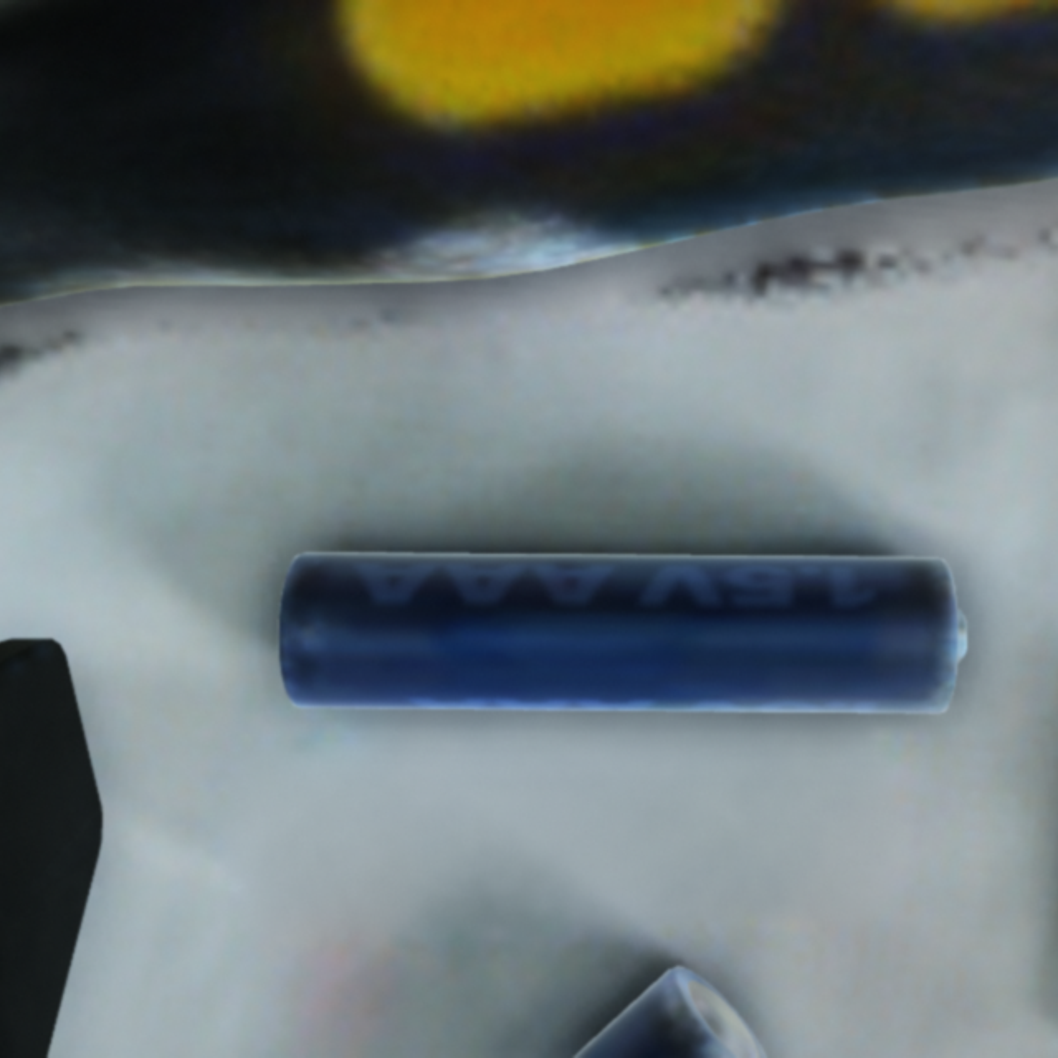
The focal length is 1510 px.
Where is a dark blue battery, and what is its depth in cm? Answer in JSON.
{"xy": [794, 652], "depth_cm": 9.4}
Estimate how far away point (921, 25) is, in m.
0.077
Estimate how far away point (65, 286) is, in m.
0.092
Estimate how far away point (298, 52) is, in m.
0.079
